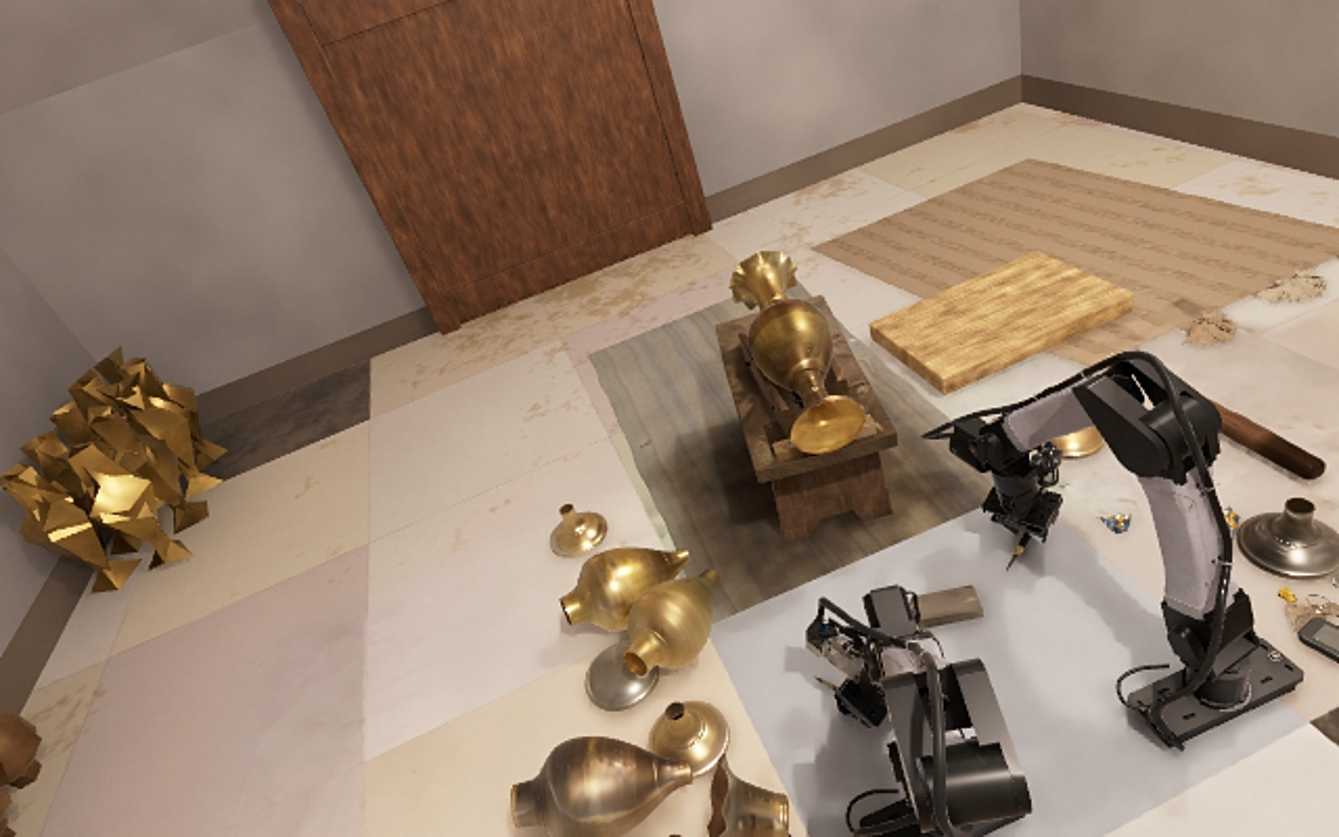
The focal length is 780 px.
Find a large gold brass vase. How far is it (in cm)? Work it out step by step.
Location: (798, 340)
Endpoints: (759, 368), (830, 334)
Span in pixels = √((830 − 759)² + (368 − 334)²) = 79 px
Physical span ≈ 12.7 cm
Depth = focal length × physical span / span in pixels = 780 × 12.7 / 79 = 125.4 cm
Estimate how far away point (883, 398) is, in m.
1.678
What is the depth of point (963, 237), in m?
2.138
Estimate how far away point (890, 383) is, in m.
1.713
